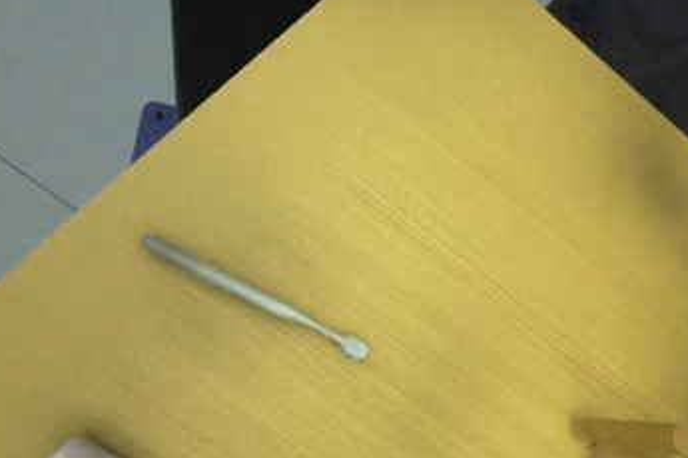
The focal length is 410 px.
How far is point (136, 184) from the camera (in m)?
0.309
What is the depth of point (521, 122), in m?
0.494
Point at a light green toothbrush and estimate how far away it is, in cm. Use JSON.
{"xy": [168, 251], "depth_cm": 29.0}
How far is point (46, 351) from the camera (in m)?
0.258
